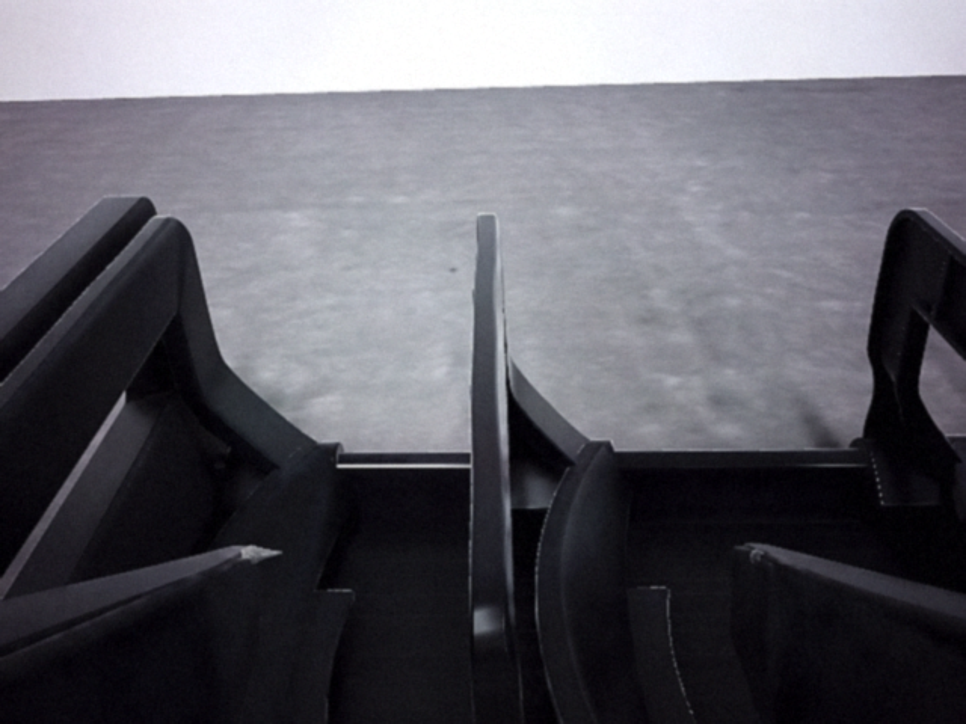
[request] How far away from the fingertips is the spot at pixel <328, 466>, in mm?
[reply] around 101 millimeters
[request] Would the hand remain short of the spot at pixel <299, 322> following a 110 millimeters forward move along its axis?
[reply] yes
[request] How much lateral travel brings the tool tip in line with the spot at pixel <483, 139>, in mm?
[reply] left: 1 millimeter
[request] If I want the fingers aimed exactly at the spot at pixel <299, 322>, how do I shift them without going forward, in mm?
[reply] left: 61 millimeters, up: 14 millimeters
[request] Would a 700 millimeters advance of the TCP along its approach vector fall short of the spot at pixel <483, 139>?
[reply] no
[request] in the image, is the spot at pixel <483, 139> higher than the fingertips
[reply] yes
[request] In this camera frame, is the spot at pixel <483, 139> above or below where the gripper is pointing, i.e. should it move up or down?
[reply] up
